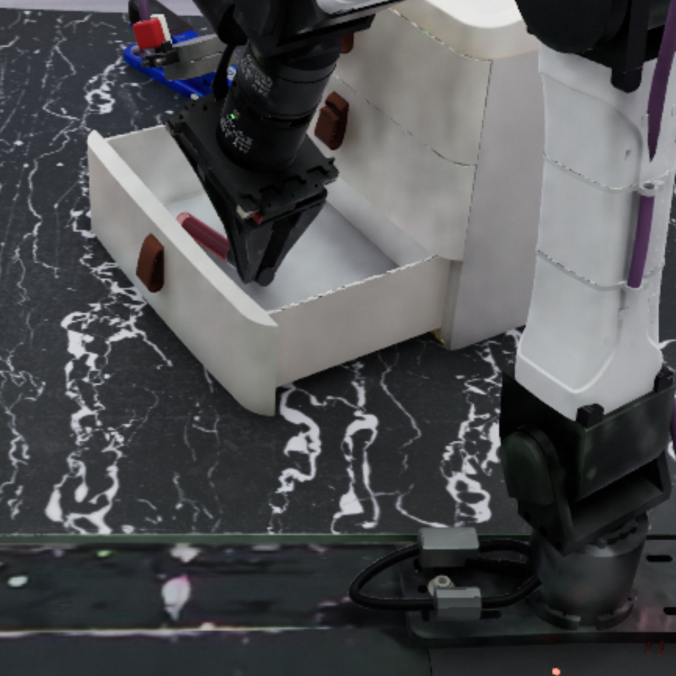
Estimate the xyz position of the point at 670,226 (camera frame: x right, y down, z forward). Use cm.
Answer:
(27.4, -9.2, 114.6)

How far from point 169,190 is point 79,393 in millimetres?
227

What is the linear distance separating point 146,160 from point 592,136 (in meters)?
0.51

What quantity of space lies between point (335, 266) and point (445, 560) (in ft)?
1.03

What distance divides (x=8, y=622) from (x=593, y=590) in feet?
1.06

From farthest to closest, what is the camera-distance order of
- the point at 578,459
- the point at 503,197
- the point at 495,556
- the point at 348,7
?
the point at 503,197 > the point at 495,556 > the point at 348,7 > the point at 578,459

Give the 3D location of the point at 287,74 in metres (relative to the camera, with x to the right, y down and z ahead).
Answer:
(-0.031, -0.160, 0.850)

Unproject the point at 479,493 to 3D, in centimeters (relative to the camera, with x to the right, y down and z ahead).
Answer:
(8.9, 9.8, 88.5)

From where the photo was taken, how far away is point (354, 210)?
109.2 cm

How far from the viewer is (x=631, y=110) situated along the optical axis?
61.8 centimetres

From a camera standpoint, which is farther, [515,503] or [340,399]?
[340,399]

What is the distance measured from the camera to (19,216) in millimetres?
1092

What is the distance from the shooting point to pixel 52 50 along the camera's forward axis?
1309 millimetres

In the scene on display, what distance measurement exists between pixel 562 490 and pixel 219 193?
0.34m

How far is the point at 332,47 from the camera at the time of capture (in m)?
0.86

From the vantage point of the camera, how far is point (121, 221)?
101.7 cm

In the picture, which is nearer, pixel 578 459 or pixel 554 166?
pixel 554 166

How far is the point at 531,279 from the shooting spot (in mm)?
999

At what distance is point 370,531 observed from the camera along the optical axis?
0.85 m

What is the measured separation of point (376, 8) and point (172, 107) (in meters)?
0.47

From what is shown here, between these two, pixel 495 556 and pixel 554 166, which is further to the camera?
pixel 495 556

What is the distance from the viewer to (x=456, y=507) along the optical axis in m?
0.87

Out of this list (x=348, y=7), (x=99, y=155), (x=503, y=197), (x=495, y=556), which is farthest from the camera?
(x=99, y=155)
